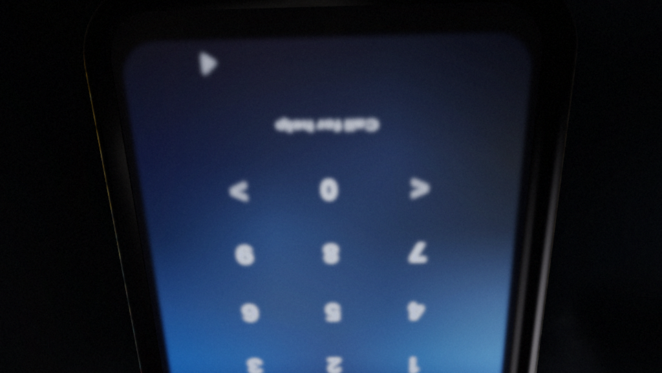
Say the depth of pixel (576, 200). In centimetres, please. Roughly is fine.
11 centimetres
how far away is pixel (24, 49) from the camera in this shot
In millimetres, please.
105 millimetres
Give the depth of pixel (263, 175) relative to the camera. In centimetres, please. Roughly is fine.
10 centimetres
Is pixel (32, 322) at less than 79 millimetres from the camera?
No
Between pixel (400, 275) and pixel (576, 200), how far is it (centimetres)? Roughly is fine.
4 centimetres
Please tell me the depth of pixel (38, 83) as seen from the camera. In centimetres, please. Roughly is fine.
11 centimetres
